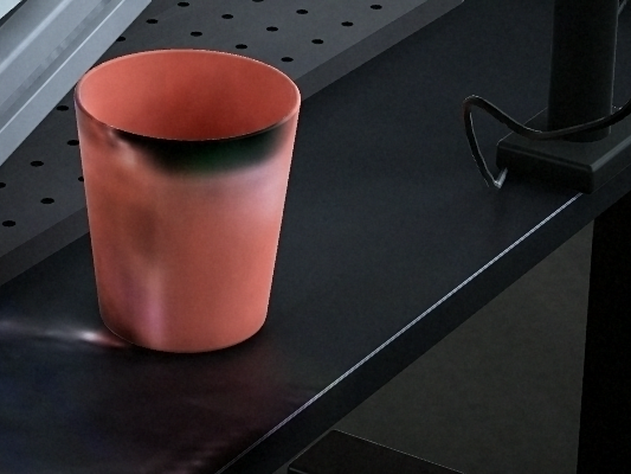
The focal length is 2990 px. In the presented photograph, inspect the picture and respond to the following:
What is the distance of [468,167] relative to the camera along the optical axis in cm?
129.8

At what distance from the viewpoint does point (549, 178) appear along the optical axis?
4.203 feet

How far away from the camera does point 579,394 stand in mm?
2616

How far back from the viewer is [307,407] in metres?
1.11

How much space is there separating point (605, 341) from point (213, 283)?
1075 millimetres

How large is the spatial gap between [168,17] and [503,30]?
0.529 ft

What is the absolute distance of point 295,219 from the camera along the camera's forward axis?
4.101 feet

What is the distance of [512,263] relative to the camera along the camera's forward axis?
123.6 cm

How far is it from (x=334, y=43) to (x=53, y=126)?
0.15 m

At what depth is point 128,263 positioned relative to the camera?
1127 millimetres

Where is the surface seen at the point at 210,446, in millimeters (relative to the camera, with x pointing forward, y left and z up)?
(1086, 38, -76)

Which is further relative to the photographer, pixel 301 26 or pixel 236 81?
pixel 301 26

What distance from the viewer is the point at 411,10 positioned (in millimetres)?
1421

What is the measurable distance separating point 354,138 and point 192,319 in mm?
213

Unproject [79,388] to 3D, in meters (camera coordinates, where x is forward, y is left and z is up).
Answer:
(1.122, 0.088, -0.057)

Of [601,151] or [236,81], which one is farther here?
[601,151]

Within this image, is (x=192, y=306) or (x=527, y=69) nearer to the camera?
(x=192, y=306)
